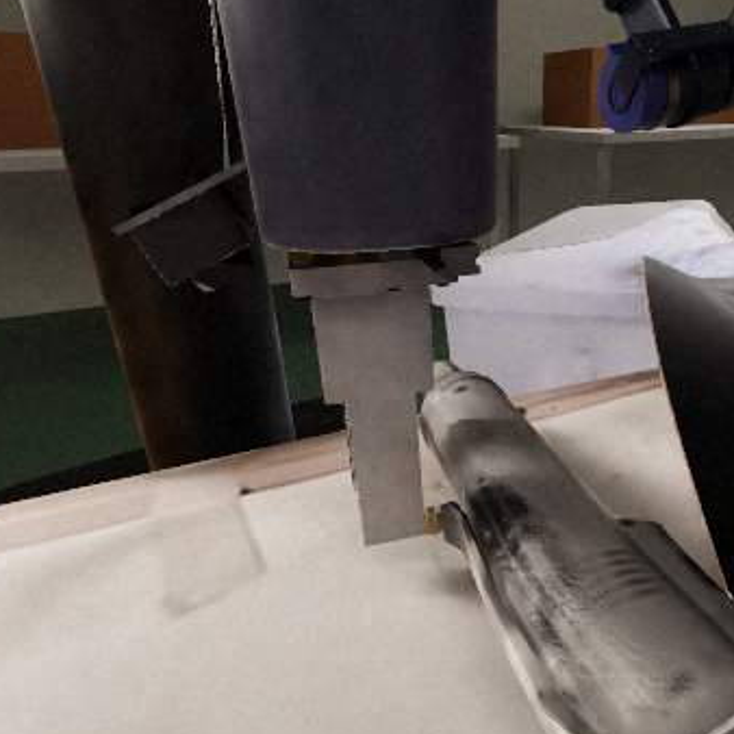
Q1. Which one is more distant from the lens: point 622,103 or the grey electric screwdriver near 700,680?
A1. point 622,103

Q2. Is point 728,231 out past 2400 mm from the camera? Answer yes or no.
A2. no

Q3. In terms of depth, which comes first from the camera: point 476,90 or point 107,233?
A3. point 476,90

Q4. From this vantage point, how far off is point 133,105?
A4. 574 mm

Q5. Which is farther from the spot the photo was taken from, point 107,263 or point 361,383?
A5. point 107,263

Q6. Judging from the image, how far is point 107,263 from the grey electric screwdriver near 700,680?
A6. 628 mm

